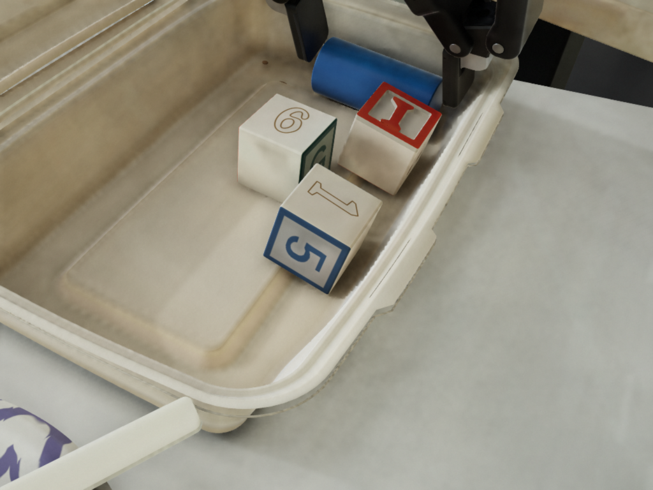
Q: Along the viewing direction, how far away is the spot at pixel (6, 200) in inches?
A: 10.6in
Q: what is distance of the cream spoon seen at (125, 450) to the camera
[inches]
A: 7.2in
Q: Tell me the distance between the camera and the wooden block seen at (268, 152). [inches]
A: 11.6in
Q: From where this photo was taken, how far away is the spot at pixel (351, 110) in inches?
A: 14.2in
